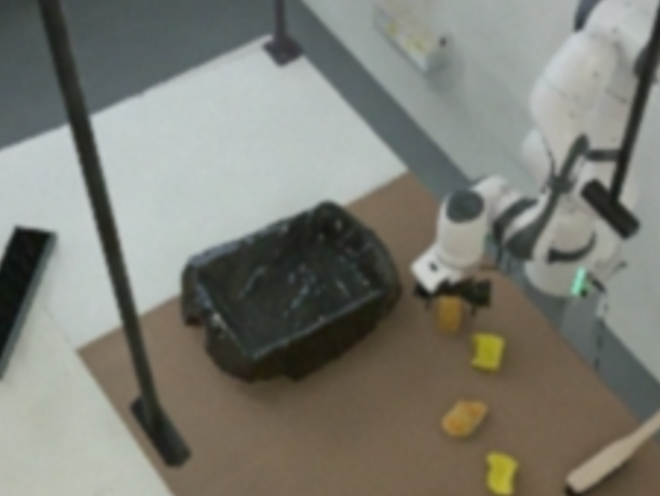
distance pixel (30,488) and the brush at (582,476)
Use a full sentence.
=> distance from pixel (30,488) to the brush at (582,476) is roughly 3 ft
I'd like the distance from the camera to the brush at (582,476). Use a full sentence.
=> The brush at (582,476) has a depth from the camera of 8 ft.
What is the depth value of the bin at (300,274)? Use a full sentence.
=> The bin at (300,274) lies at roughly 8 ft from the camera.
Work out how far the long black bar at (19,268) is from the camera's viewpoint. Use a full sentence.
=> The distance between the lens and the long black bar at (19,268) is 9 ft.
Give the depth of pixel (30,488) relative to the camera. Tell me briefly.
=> Pixel (30,488) is at a depth of 8 ft.
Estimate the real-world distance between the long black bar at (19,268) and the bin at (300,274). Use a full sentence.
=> The vector from the long black bar at (19,268) to the bin at (300,274) has a length of 2 ft.
